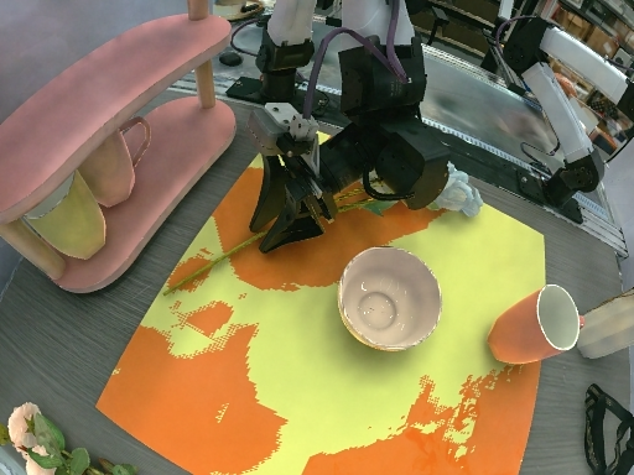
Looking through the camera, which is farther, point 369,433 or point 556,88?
point 556,88

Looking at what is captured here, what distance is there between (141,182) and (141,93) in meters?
0.18

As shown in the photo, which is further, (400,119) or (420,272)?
(420,272)

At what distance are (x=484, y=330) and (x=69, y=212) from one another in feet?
1.70

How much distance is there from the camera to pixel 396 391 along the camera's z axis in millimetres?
313

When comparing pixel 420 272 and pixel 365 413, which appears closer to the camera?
pixel 365 413

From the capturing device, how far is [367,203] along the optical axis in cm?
40.6

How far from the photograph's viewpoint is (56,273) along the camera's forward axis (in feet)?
0.94

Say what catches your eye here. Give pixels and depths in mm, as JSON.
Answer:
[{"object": "mug", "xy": [513, 337], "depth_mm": 291}, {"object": "pink tiered rack", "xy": [172, 156], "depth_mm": 412}, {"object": "bowl", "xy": [385, 292], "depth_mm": 365}]

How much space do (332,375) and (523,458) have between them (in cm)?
30.3

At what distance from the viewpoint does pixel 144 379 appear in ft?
0.93

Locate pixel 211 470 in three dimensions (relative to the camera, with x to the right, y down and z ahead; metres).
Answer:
(-0.111, 0.245, 0.243)

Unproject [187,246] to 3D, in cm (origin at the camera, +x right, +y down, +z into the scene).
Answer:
(-16.9, 1.2, 37.5)

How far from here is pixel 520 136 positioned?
0.63 m

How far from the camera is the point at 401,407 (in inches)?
11.95

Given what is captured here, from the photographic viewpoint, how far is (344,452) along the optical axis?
0.894ft

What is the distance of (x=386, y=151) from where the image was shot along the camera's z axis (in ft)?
0.95

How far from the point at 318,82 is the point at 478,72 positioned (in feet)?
1.91
